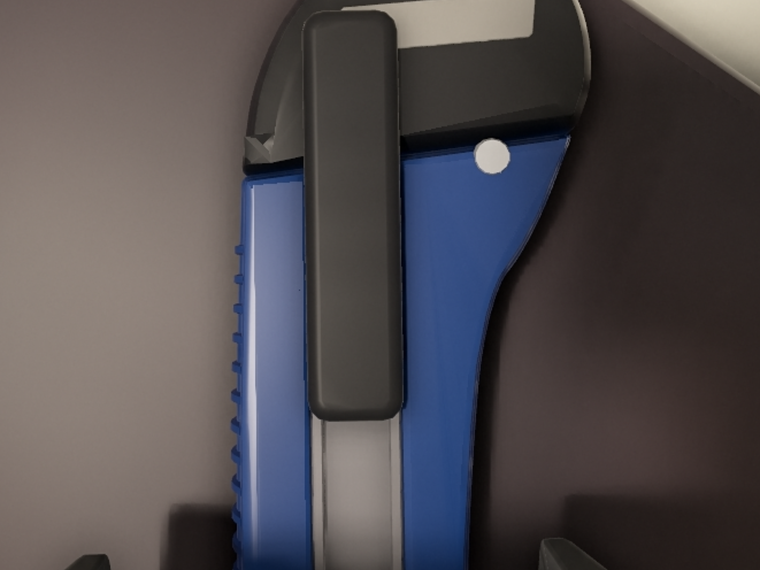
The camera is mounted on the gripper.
<question>I need to know whether the blue utility knife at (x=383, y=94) is less than 3.2 inches from the hand's fingertips. True or false?</question>
<answer>True.</answer>
<question>What left-right shift would put the TCP in line with the surface at (x=699, y=120)? Answer in inches.</question>
<answer>Close to 2.0 inches right.</answer>
<question>Would the gripper still be short of the surface at (x=699, y=120) after advancing 0.65 inches in the direction it points? True or false?</question>
<answer>True.</answer>
